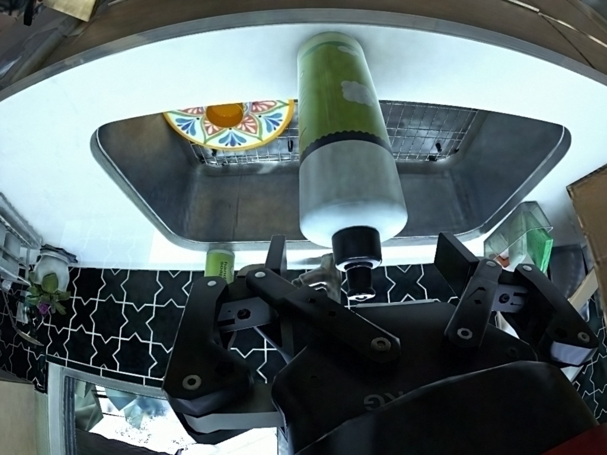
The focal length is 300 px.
<question>What's the camera depth reading for the potted plant at column 49, row 281?</question>
<answer>58.1 centimetres</answer>
<question>Which of these is closer to the viewer: the spot at pixel column 290, row 433 or the bottle at column 357, row 143?</question>
<answer>The spot at pixel column 290, row 433</answer>
<question>Measure how far the sink grid at column 438, row 150 and the bottle at column 357, row 143 are from each other.</question>
<answer>62.5 centimetres</answer>
<question>Estimate depth: the clear sponge holder at column 537, row 218.</question>
<answer>44.7 centimetres</answer>
<question>Estimate depth: the spot at pixel column 37, row 47.</question>
<answer>28.9 centimetres</answer>
